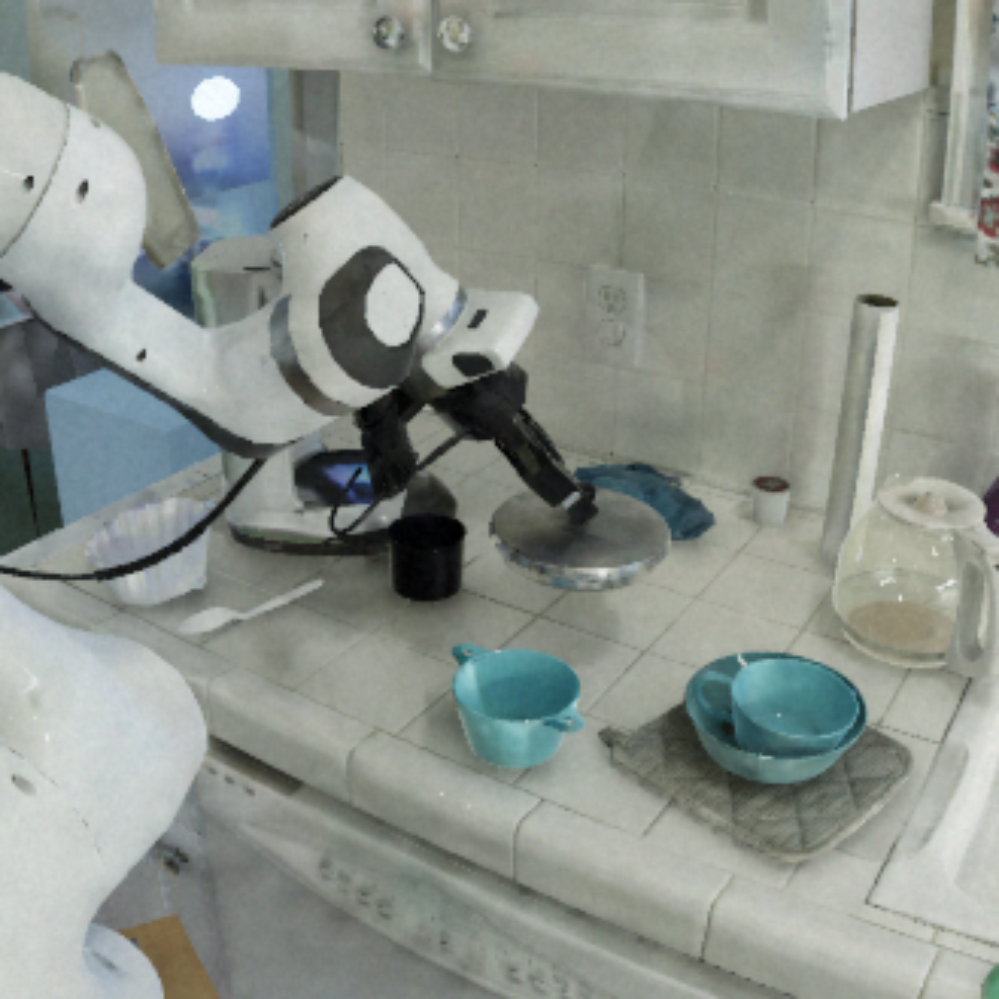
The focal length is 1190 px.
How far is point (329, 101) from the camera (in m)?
1.50
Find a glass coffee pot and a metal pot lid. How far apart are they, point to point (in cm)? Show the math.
Glass coffee pot: at (921, 563), depth ≈ 95.2 cm
Metal pot lid: at (617, 538), depth ≈ 98.2 cm
Gap in the image plane ≈ 26.3 cm
Depth gap = 98.2 - 95.2 = 3.0 cm
Total distance = √(gap in the image plane² + depth gap²) = √(26.3² + 3.0²) = 26.5 cm
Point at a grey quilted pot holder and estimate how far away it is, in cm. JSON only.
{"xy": [791, 827], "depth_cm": 79.8}
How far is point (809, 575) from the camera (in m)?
1.16
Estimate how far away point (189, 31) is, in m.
1.21
